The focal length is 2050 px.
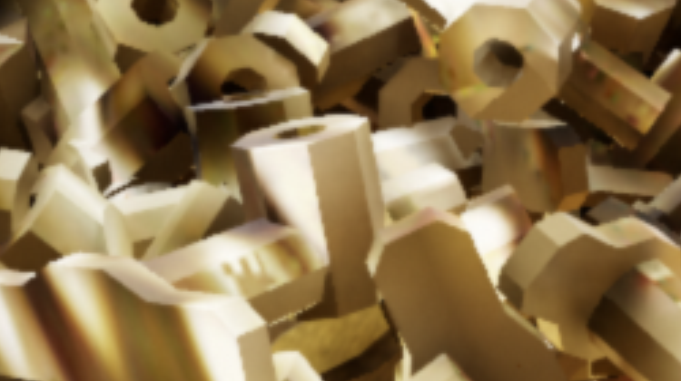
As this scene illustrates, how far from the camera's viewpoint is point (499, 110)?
22.6 centimetres

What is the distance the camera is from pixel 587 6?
0.25 m

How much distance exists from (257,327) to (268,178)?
0.03m

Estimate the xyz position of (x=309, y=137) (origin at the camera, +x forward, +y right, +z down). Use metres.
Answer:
(0.207, -0.003, -0.005)

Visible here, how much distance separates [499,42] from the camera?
23.1 cm

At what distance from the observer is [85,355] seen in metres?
0.20

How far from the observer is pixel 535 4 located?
0.734ft

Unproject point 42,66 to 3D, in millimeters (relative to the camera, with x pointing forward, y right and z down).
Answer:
(246, -36, -15)

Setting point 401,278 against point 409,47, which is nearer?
point 401,278

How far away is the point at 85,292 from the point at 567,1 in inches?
2.78

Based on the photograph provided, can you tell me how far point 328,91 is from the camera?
24.8 cm

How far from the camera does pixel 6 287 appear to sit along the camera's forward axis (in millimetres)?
202

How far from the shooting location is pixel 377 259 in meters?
0.19

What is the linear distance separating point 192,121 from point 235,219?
0.051ft

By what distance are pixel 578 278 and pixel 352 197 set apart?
2.4cm
